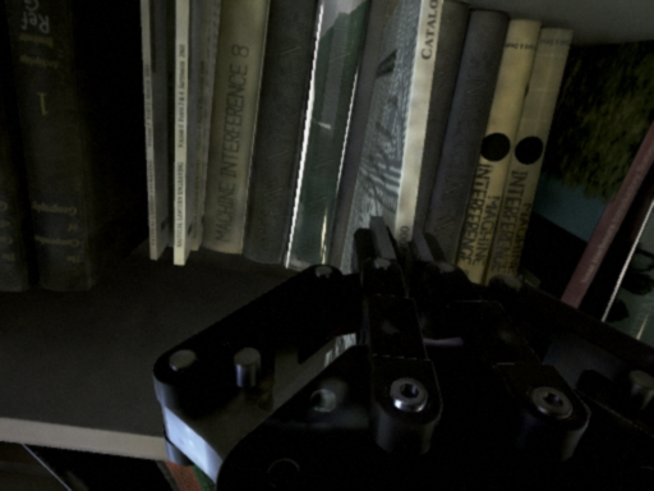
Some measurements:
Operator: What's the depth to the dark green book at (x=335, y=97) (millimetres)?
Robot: 349
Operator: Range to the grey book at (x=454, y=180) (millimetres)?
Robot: 381
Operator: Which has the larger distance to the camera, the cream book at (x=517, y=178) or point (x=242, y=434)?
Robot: cream book at (x=517, y=178)
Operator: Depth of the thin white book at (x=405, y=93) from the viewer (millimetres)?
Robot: 137
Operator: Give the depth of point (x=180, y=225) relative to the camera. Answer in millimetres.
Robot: 345
